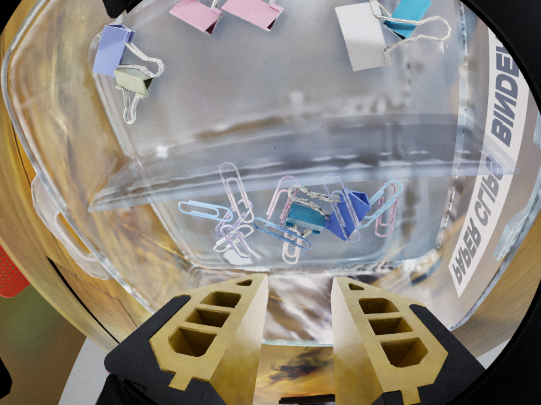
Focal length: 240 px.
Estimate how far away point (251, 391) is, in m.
0.070
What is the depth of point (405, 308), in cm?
6.3
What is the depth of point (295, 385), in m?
0.347
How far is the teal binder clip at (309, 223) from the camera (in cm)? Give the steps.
True size: about 1.6 cm
Endpoints: (287, 216), (323, 228)
Apparent size = sqrt((323 - 287)^2 + (228 - 216)^2) = 38 px
Distance from the camera = focal length * true size / apparent size = 240 * 1.6 / 38 = 10.1 cm
